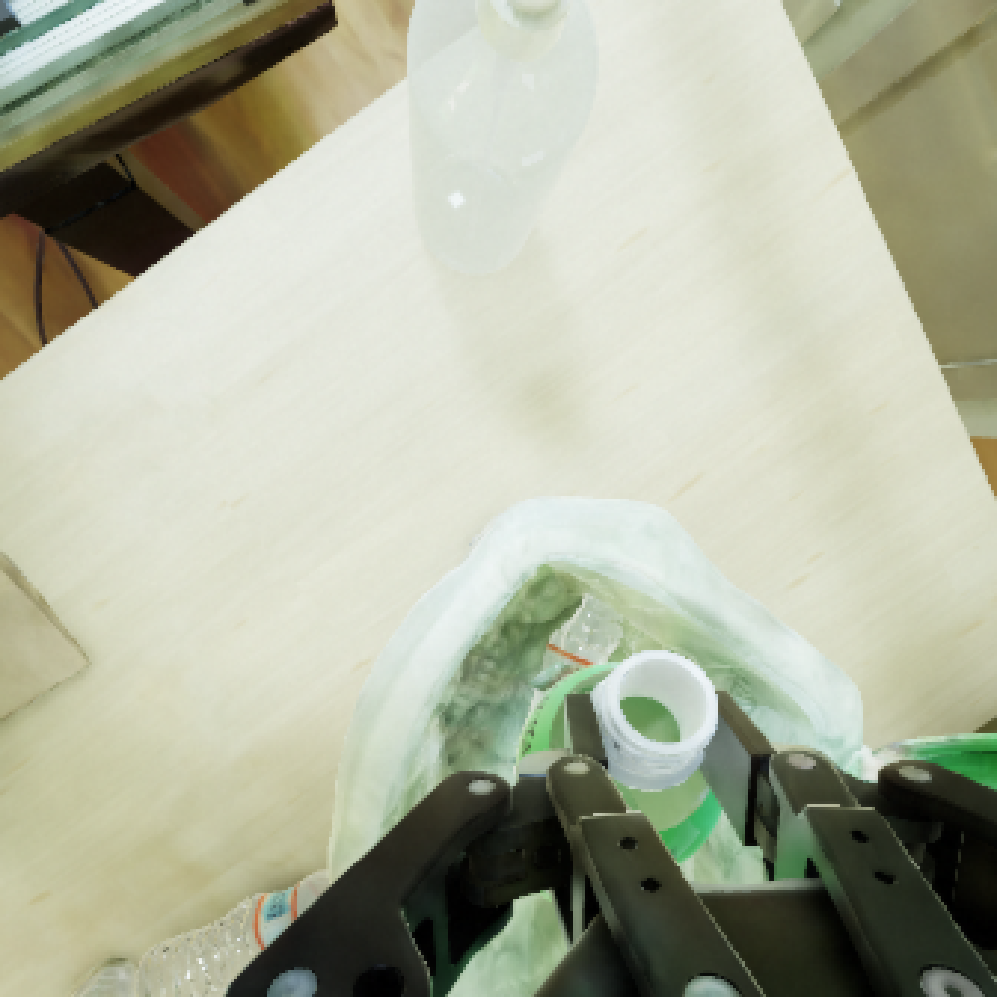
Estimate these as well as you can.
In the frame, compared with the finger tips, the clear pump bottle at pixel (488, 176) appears higher.
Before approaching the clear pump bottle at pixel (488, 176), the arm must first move 4.3 centimeters to the left and 16.9 centimeters up.
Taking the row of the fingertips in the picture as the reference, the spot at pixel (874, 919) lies below it.
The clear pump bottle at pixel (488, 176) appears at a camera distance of 24.1 centimeters.
